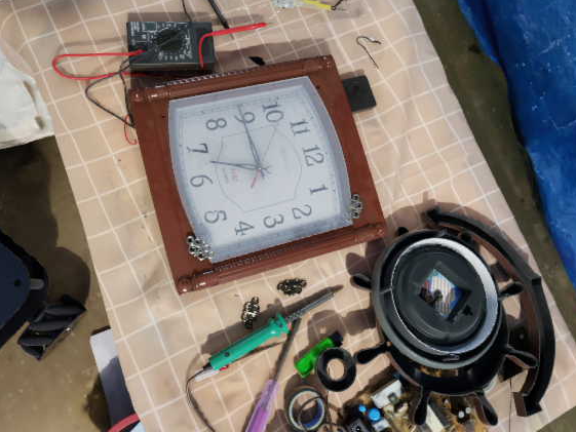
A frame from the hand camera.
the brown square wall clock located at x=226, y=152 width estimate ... 32.1 centimetres.
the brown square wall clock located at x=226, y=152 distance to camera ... 65.7 centimetres.
